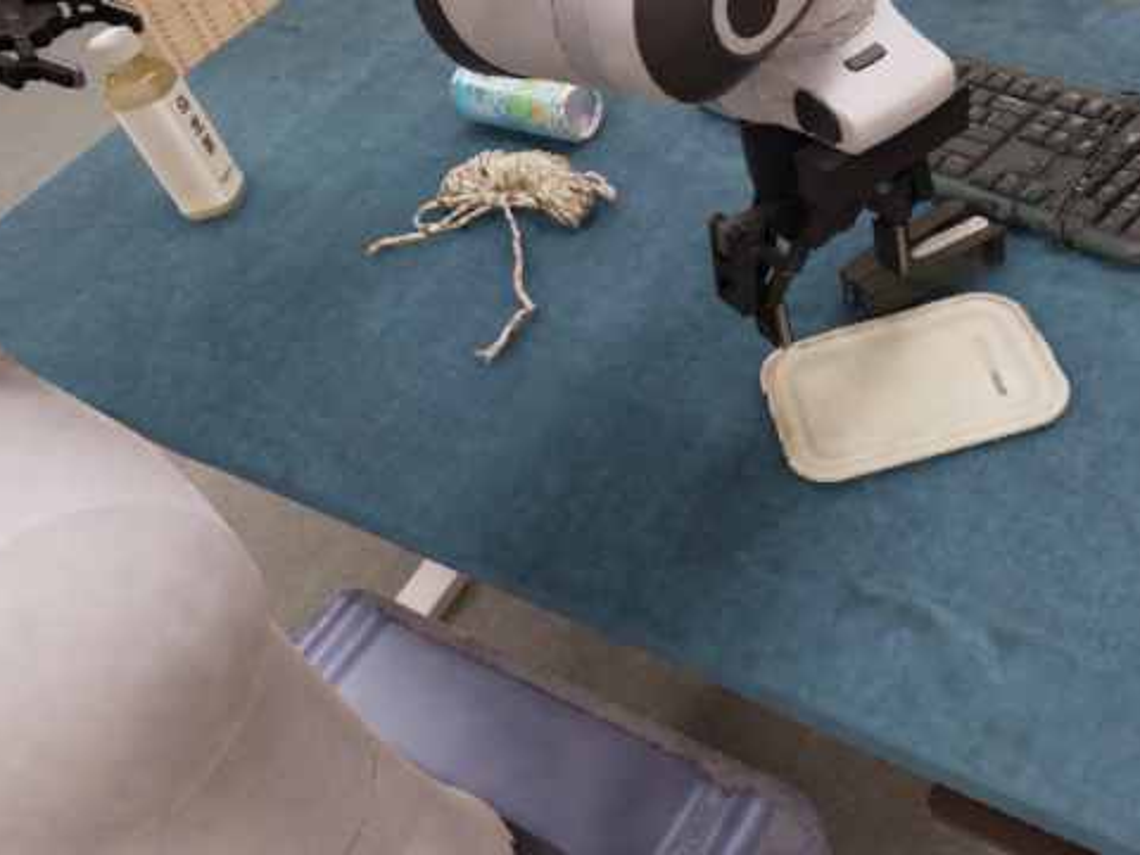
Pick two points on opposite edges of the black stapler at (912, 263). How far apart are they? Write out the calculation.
True size ~ 11.3 cm
Opposite edges: (843, 298), (990, 225)
Size in pixels = sqrt((990 - 843)**2 + (298 - 225)**2) = 164 px
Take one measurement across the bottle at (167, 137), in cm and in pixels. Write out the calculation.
True size ~ 6.9 cm
Opposite edges: (142, 155), (203, 114)
Size in pixels = sqrt((203 - 142)**2 + (155 - 114)**2) = 73 px
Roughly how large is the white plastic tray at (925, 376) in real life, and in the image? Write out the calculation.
True size ~ 17.8 cm
Opposite edges: (774, 424), (1048, 346)
Size in pixels = sqrt((1048 - 774)**2 + (424 - 346)**2) = 285 px
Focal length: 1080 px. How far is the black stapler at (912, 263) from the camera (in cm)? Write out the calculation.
Distance from the camera = focal length * true size / size in pixels = 1080 * 11.3 / 164 = 74.4 cm
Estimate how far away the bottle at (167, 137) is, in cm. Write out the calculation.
Distance from the camera = focal length * true size / size in pixels = 1080 * 6.9 / 73 = 102.1 cm
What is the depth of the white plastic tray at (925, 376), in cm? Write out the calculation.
Distance from the camera = focal length * true size / size in pixels = 1080 * 17.8 / 285 = 67.5 cm
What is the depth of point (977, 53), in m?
0.931
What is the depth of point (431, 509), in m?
0.734
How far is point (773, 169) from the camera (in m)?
0.582
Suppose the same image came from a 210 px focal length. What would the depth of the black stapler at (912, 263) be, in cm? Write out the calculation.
Distance from the camera = focal length * true size / size in pixels = 210 * 11.3 / 164 = 14.5 cm
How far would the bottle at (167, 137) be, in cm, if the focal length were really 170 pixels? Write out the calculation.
Distance from the camera = focal length * true size / size in pixels = 170 * 6.9 / 73 = 16.1 cm
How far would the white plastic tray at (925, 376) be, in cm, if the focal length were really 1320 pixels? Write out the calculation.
Distance from the camera = focal length * true size / size in pixels = 1320 * 17.8 / 285 = 82.4 cm
